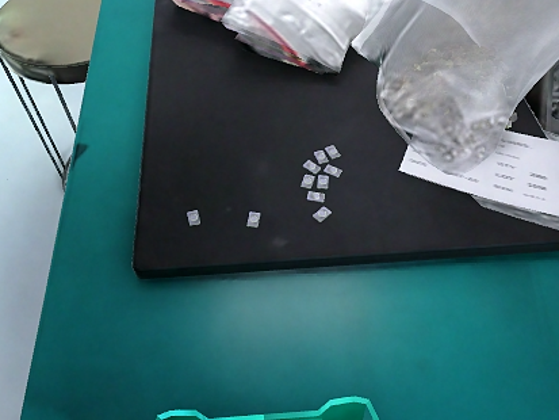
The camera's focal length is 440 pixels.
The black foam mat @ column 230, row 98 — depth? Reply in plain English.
The camera is separated from the black foam mat @ column 230, row 98 by 30.0 centimeters.
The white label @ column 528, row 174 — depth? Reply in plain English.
The camera is separated from the white label @ column 528, row 174 by 26.6 centimeters.
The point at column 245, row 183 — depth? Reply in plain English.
The camera is separated from the point at column 245, row 183 by 25.8 centimeters.
